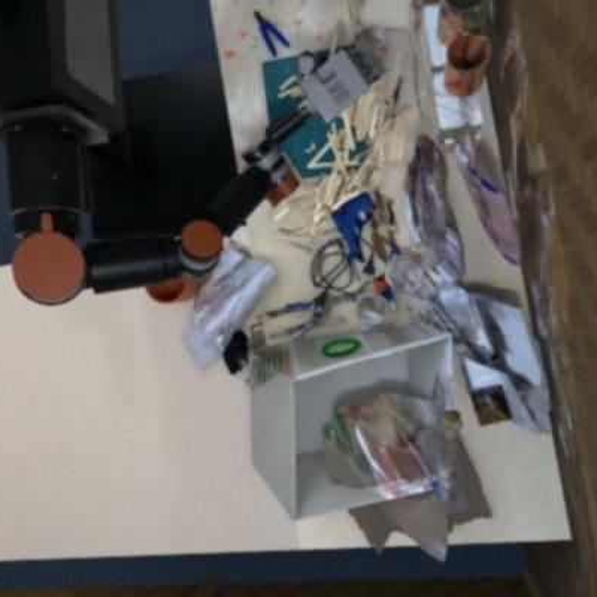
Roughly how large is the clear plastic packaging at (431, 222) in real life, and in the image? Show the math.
Real size ≈ 29.8 cm
Edges: (414, 145), (444, 280)
Apparent size = sqrt((444 - 414)^2 + (280 - 145)^2) = 138 px
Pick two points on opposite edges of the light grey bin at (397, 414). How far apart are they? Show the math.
Real size ≈ 51.1 cm
Edges: (339, 331), (384, 544)
Apparent size = sqrt((384 - 339)^2 + (544 - 331)^2) = 218 px
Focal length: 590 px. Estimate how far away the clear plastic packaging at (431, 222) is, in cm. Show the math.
Distance from the camera = focal length * real size / apparent size = 590 * 29.8 / 138 = 127.4 cm
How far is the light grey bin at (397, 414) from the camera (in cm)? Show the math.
Distance from the camera = focal length * real size / apparent size = 590 * 51.1 / 218 = 138.3 cm
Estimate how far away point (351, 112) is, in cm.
141.9
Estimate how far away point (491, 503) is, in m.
1.337
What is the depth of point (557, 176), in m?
0.974
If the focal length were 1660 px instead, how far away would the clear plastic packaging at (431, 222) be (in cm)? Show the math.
Distance from the camera = focal length * real size / apparent size = 1660 * 29.8 / 138 = 358.5 cm
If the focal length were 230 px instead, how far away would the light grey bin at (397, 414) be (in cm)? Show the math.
Distance from the camera = focal length * real size / apparent size = 230 * 51.1 / 218 = 53.9 cm
